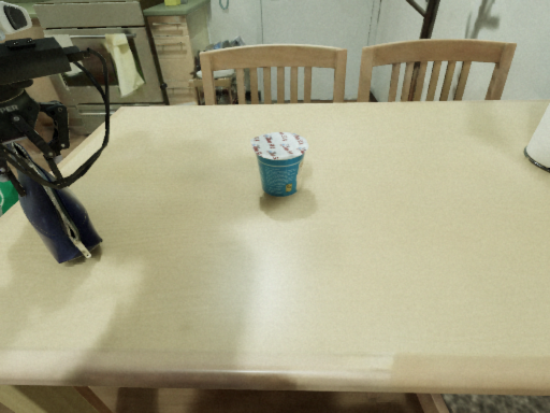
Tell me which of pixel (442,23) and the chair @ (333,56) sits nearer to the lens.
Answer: chair @ (333,56)
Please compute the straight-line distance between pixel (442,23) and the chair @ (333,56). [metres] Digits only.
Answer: 1.011
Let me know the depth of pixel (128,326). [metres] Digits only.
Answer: 0.367
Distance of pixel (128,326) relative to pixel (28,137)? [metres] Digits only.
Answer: 0.265
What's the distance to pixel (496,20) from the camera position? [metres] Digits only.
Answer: 1.199
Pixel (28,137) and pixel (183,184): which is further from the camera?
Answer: pixel (183,184)
